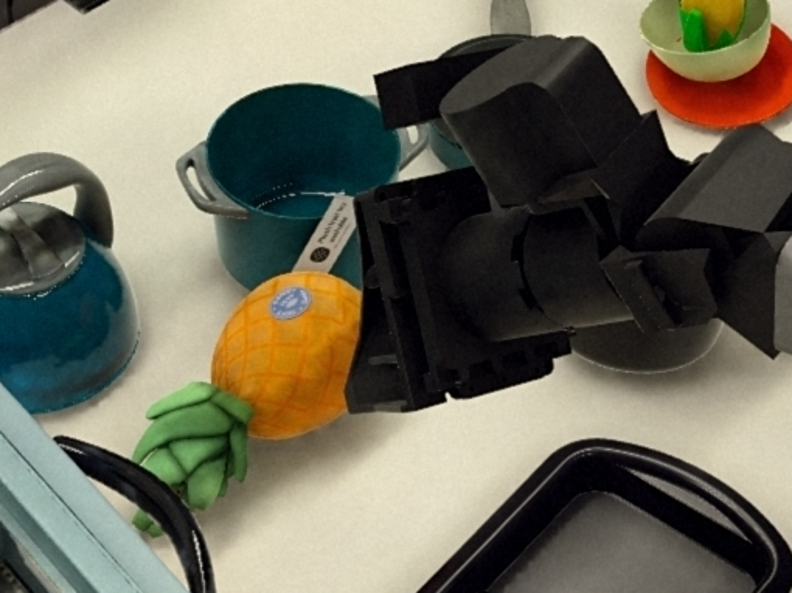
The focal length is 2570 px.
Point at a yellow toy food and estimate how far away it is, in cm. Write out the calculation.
Position in the image: (710, 20)
Edges: (678, 5), (746, 5)
Span in the image = 746 - 678 = 68 px
Physical span ≈ 4.3 cm
Depth = focal length · physical span / span in the image = 2570 · 4.3 / 68 = 162.5 cm
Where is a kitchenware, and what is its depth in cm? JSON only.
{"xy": [28, 250], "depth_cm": 143.2}
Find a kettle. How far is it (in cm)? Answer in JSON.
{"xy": [67, 356], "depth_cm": 144.5}
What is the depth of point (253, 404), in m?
1.405
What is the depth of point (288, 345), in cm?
140.3
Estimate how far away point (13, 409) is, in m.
1.207
